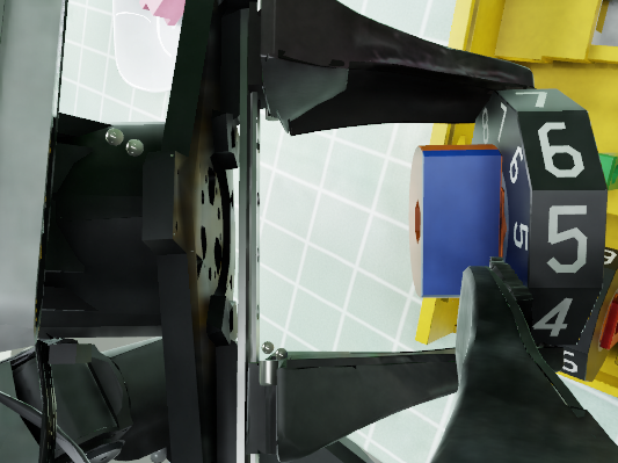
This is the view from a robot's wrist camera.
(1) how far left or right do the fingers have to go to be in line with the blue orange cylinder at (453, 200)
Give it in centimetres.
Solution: left by 1.6 centimetres
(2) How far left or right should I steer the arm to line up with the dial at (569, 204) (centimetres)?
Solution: right by 0.4 centimetres
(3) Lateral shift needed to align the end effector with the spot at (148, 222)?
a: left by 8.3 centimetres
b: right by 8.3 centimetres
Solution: a: left by 8.3 centimetres
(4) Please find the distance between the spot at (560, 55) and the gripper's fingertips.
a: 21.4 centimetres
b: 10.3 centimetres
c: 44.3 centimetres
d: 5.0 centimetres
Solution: a: 21.4 centimetres
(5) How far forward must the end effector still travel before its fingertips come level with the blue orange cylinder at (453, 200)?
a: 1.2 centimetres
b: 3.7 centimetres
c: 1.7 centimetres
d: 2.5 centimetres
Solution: b: 3.7 centimetres
